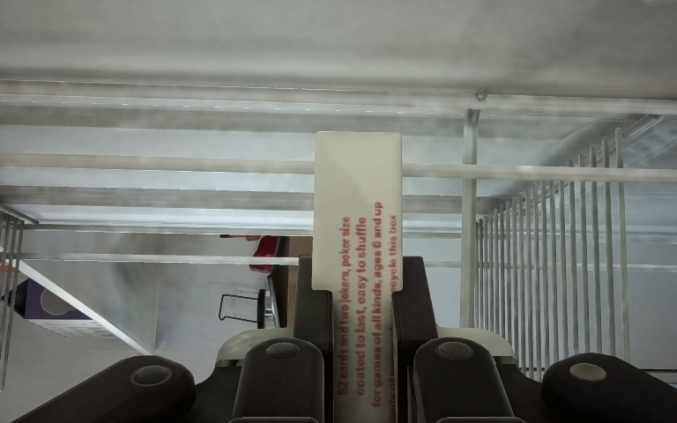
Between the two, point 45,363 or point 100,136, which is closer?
point 100,136

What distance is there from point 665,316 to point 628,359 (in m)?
0.992

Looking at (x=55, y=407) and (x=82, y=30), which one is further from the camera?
(x=82, y=30)

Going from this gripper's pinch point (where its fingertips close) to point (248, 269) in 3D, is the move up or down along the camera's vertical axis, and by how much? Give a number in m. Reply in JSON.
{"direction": "down", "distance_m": 0.110}

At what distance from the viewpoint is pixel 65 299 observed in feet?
3.683

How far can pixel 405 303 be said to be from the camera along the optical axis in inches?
5.60

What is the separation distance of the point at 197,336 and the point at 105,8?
5.315 ft

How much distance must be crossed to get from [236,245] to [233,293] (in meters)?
0.112

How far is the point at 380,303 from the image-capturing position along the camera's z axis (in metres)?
0.147

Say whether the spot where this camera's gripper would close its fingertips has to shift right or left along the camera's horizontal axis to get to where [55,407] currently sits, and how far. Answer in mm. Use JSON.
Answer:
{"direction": "left", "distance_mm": 42}

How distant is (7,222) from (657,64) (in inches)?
16.41

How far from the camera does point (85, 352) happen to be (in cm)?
175.1

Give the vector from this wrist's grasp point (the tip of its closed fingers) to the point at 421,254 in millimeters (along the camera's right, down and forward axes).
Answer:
(119, 44, 1038)

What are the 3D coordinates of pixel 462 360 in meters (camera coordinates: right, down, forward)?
(0.018, 0.022, 0.119)

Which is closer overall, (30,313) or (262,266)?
(30,313)

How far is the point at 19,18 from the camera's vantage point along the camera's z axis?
0.211 m

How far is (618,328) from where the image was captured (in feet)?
3.892

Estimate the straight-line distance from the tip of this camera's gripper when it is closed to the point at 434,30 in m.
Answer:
0.085

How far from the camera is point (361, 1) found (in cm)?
19.8

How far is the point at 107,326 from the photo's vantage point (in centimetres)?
135.5

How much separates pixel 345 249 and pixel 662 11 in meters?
0.111

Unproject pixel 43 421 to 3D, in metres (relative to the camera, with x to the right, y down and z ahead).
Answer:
(-0.038, 0.027, 0.105)

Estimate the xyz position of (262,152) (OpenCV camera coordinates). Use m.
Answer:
(-0.035, -0.027, 0.370)

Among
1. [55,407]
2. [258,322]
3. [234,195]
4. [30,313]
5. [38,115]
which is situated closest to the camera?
[55,407]

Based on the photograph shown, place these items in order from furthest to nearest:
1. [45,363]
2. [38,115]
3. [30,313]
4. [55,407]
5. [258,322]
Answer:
1. [45,363]
2. [258,322]
3. [30,313]
4. [38,115]
5. [55,407]

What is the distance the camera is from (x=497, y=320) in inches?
18.41

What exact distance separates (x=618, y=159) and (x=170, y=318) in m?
1.578
